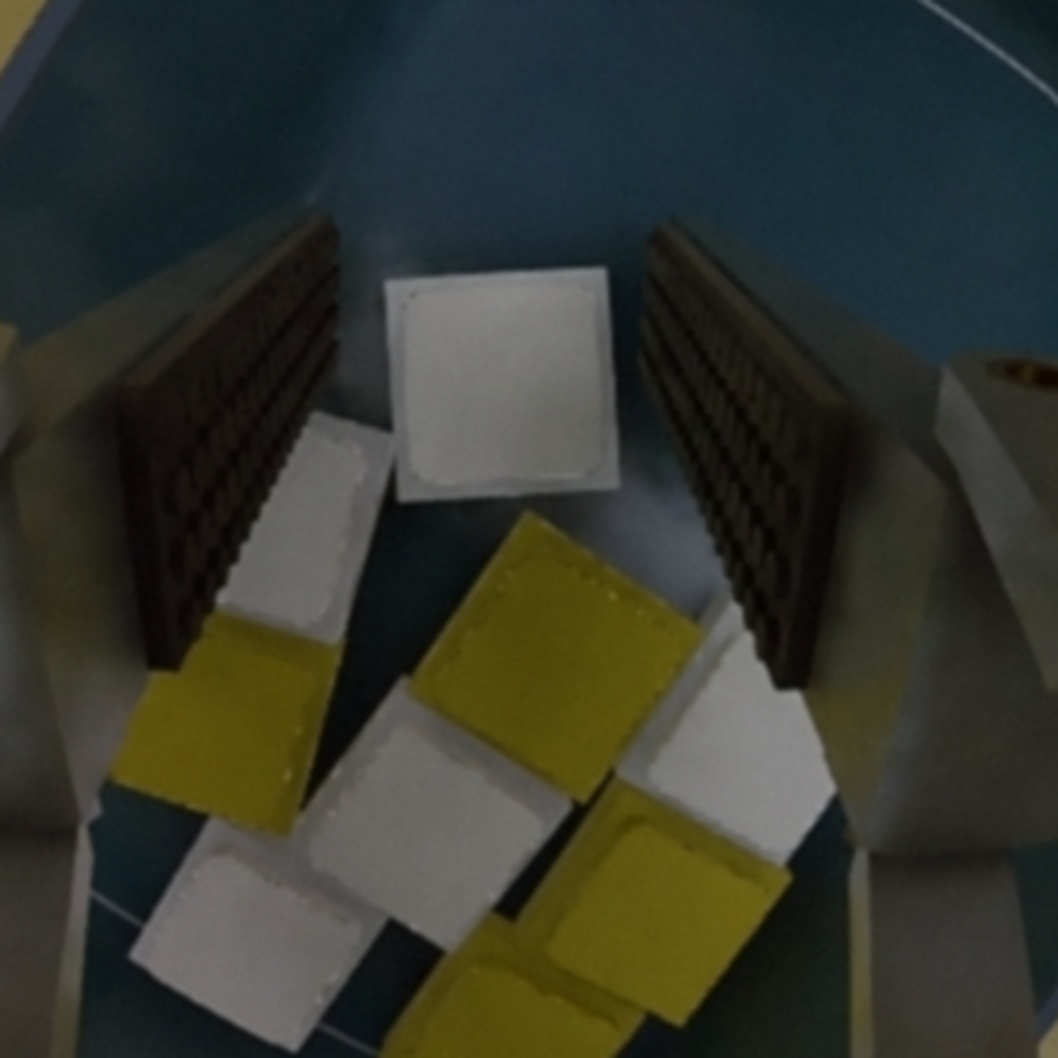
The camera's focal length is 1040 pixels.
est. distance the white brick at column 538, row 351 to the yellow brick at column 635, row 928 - 86 mm
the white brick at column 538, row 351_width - 31 mm
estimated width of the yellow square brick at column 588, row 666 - 32 mm
